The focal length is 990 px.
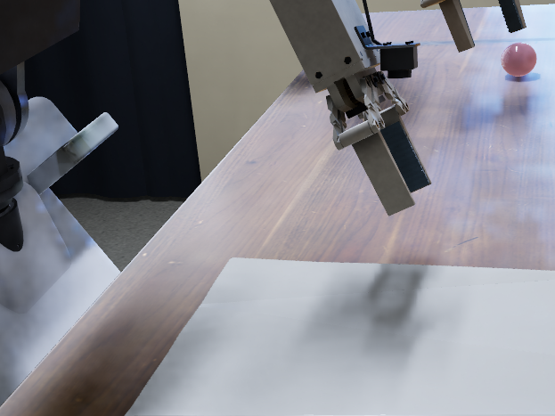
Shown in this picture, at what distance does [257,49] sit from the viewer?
294.9 centimetres

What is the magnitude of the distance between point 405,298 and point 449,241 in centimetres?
11.3

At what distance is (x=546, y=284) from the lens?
2.453 ft

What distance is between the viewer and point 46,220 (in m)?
1.194

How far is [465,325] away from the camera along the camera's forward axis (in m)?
0.702

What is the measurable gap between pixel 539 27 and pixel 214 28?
161.7cm

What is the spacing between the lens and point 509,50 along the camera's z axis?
123.5 cm

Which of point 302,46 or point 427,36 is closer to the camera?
point 302,46

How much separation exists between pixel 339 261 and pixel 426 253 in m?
0.070

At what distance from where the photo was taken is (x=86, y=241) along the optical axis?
1.263m

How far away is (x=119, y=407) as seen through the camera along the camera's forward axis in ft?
2.126

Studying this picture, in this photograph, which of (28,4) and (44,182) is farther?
(44,182)

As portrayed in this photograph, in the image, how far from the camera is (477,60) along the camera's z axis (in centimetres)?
134.1

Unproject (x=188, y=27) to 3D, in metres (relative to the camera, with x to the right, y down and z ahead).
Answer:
(-0.269, -0.548, 2.976)

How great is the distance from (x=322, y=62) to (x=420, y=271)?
185mm

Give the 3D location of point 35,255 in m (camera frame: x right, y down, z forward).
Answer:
(-0.287, 0.056, 1.152)

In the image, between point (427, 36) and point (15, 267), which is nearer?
point (15, 267)

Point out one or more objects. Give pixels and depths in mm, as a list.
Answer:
- thin rectangular slab (509, 348): 668 mm
